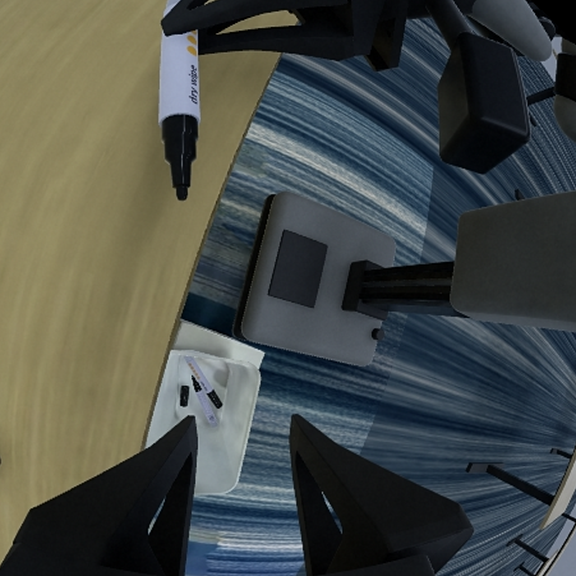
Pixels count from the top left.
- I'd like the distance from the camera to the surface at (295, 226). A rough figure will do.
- 89 centimetres or so.
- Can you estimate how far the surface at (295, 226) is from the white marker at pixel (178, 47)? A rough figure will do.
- Around 80 centimetres.
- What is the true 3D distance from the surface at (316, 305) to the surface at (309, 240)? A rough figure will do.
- Just about 19 centimetres.
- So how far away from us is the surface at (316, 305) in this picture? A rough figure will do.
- Depth: 90 centimetres.
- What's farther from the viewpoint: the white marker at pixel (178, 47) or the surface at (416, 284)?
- That's the surface at (416, 284).
